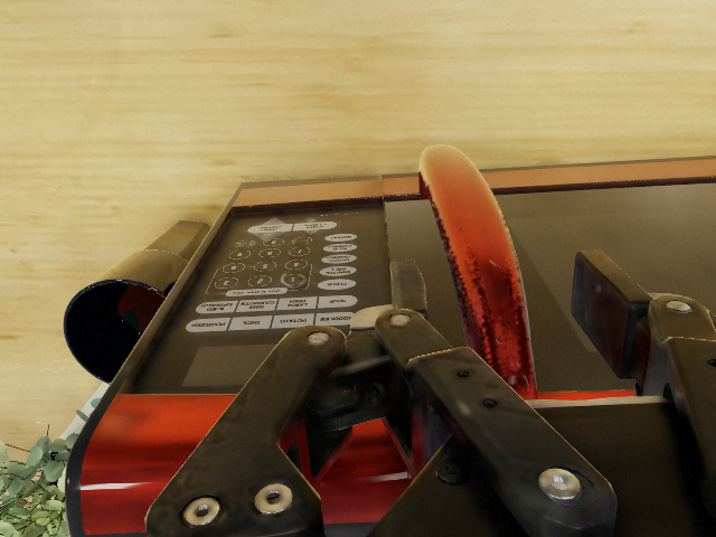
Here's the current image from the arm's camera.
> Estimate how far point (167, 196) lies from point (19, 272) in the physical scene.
about 14.7 centimetres
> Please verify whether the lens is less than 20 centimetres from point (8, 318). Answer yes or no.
no
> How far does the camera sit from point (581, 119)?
about 39.1 centimetres
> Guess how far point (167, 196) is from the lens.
about 41.9 centimetres
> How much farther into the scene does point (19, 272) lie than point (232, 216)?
about 11.3 centimetres
